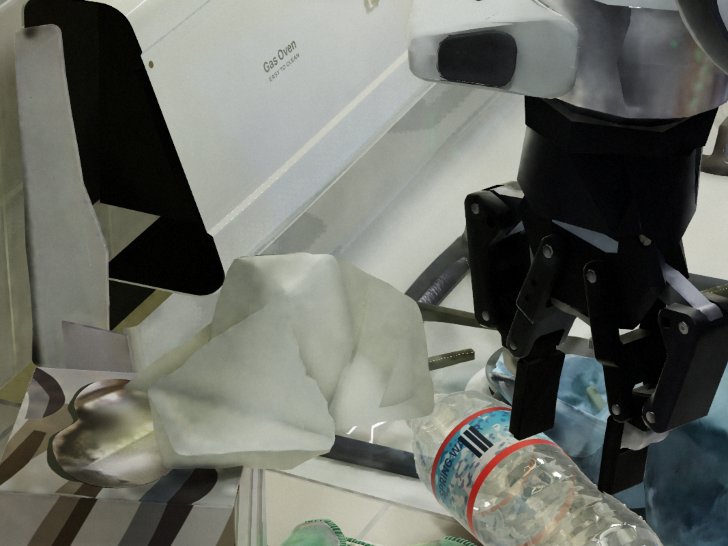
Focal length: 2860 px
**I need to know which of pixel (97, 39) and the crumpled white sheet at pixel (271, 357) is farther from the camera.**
pixel (97, 39)

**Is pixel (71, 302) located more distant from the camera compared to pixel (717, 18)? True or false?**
true

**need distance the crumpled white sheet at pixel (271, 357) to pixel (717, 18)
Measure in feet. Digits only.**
1.3

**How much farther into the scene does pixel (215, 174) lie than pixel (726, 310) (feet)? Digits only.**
1.2

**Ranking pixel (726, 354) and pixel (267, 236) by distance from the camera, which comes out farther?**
pixel (267, 236)

